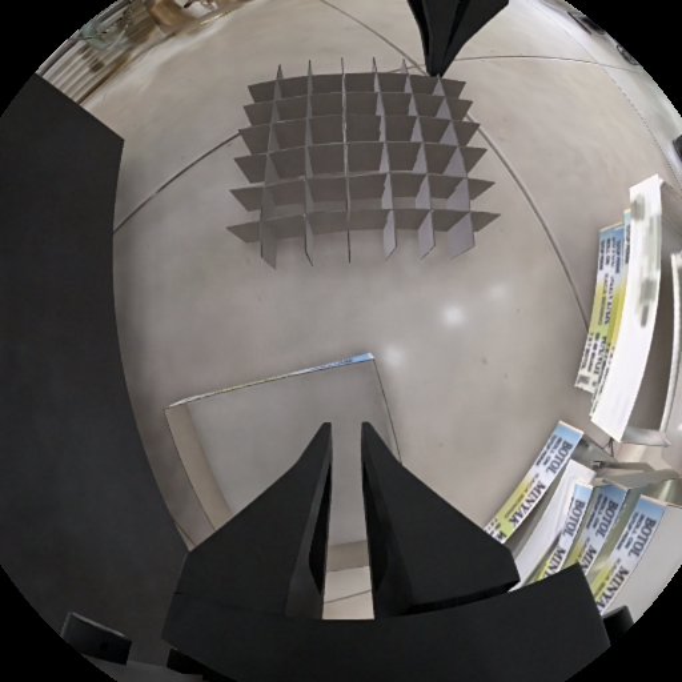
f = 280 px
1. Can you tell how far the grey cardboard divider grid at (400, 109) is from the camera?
5.0 inches
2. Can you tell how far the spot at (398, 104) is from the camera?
4.8 inches
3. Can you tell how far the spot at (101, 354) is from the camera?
4.9 inches
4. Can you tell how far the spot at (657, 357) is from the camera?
3.8 inches
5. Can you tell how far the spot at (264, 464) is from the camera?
7.2 inches
